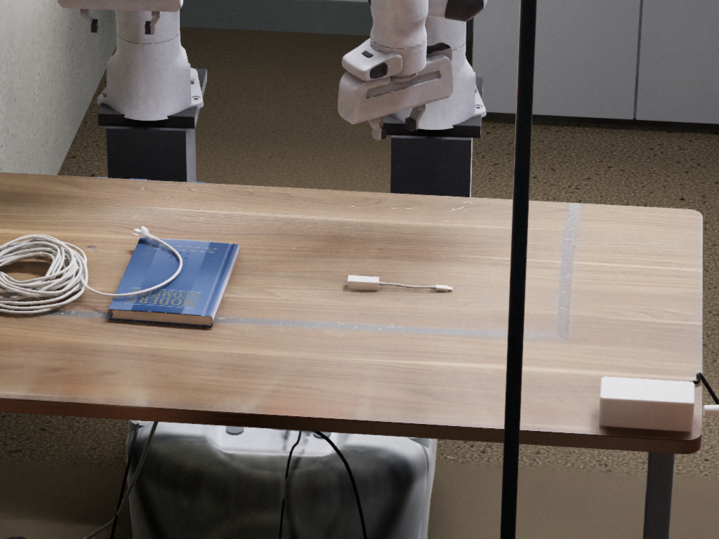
Question: Compute the norm of the vector from the white power box at 644,406 to the white connector at 369,281. (in m) Answer in JSON.
Answer: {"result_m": 0.57}

Question: The white connector at 369,281: less than 7 m from camera? Answer in JSON.
Answer: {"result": true}

Question: For this image, determine the depth of the white power box at 644,406. (in m) Answer in JSON.
Answer: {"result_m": 4.13}

Question: What distance is the spot at pixel 181,352 from the camera at? (in m) Answer in JSON.
Answer: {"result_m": 4.33}

Question: Estimate how far from the lens the spot at pixel 455,447 is. (in m) Answer in JSON.
Answer: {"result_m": 5.71}

Question: Measure how far the spot at pixel 252,309 and the spot at pixel 410,136 are from each other. (in m) Answer in JSON.
Answer: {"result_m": 0.67}

Question: what depth is the spot at pixel 410,136 at
(in m) Answer in JSON.
Answer: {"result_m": 5.00}

Question: How much distance lies between the spot at pixel 581,250 and the spot at pixel 455,447, point to point? (in m) Answer in JSON.
Answer: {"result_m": 1.16}

